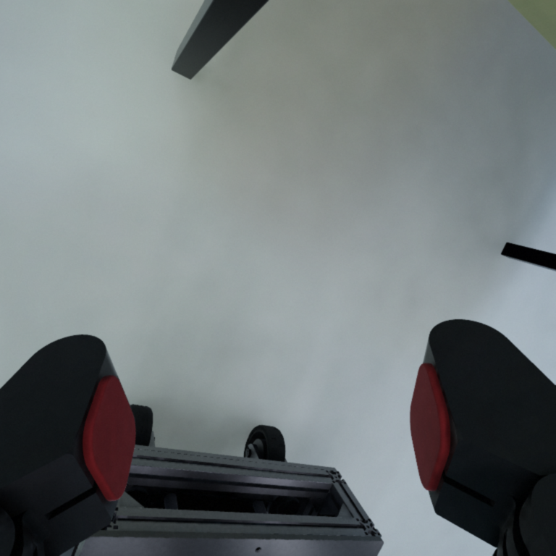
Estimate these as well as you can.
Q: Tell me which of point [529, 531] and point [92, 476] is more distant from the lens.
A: point [92, 476]
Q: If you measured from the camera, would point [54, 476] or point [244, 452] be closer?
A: point [54, 476]
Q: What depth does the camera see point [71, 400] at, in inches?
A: 4.5
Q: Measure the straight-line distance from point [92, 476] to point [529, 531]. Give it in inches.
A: 4.3
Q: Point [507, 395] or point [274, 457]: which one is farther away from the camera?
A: point [274, 457]
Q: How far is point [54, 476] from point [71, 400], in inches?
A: 0.8
